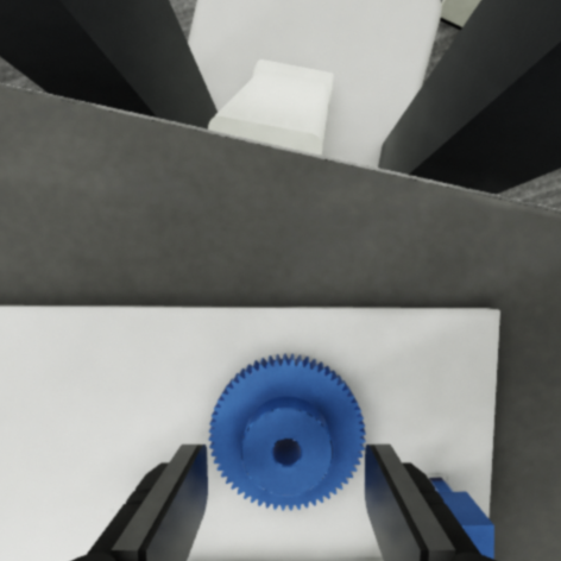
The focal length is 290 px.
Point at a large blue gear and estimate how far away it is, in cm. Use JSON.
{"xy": [260, 424], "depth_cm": 10.4}
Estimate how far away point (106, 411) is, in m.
0.125
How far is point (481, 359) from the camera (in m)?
0.124
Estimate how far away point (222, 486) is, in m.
0.127
